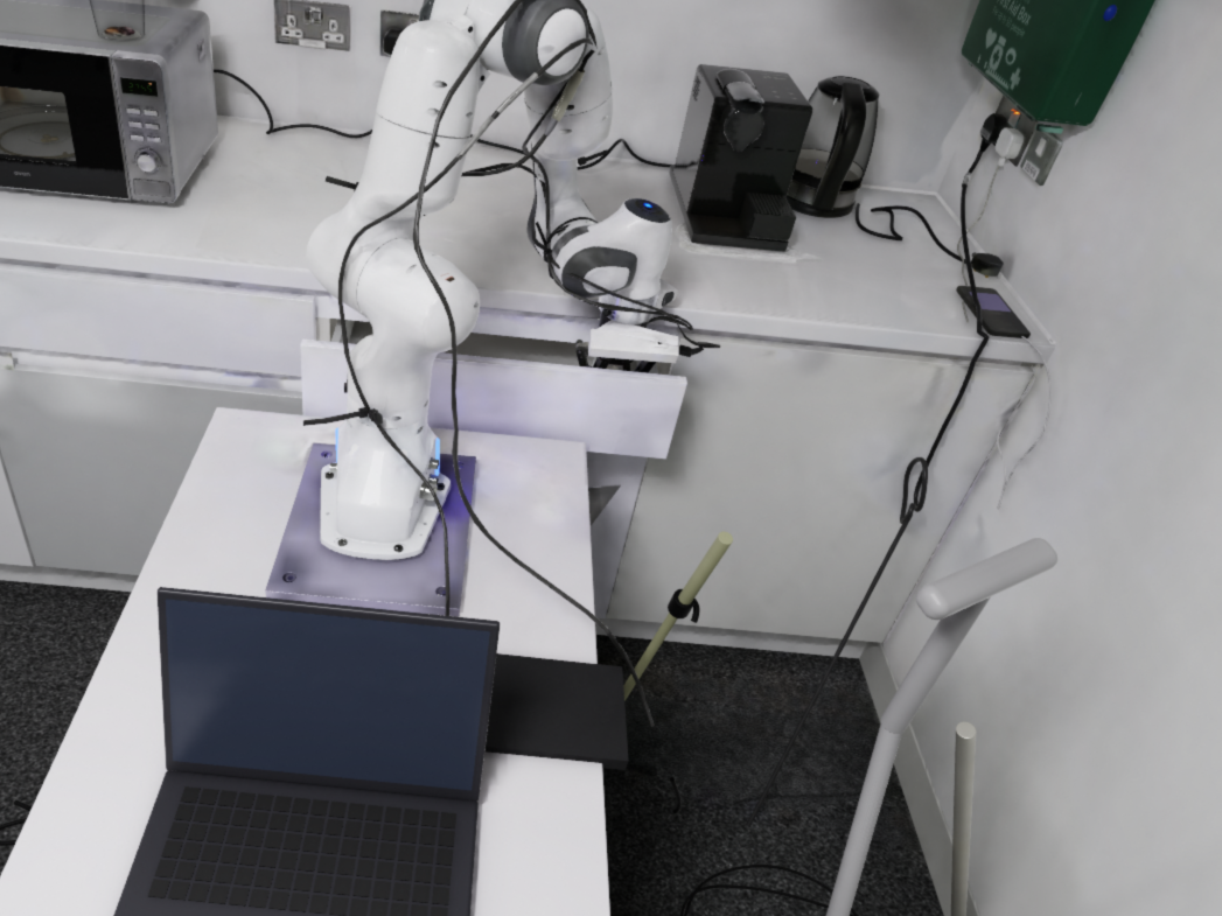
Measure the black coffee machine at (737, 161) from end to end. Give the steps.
Actual span ≈ 34.5 cm
Edge pixels: (724, 245), (752, 68)
Span in the image = √((752 - 724)² + (245 - 68)²) = 179 px
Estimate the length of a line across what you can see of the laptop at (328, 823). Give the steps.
Actual span ≈ 32.9 cm
Edge pixels: (152, 806), (476, 838)
Span in the image = √((476 - 152)² + (838 - 806)²) = 326 px
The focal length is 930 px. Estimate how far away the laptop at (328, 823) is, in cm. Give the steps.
Depth = focal length · actual span / span in the image = 930 · 32.9 / 326 = 93.9 cm
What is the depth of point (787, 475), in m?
1.722
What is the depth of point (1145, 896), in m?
1.225
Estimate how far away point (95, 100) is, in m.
1.479
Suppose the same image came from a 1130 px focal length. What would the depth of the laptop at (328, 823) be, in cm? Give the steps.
Depth = focal length · actual span / span in the image = 1130 · 32.9 / 326 = 114.0 cm
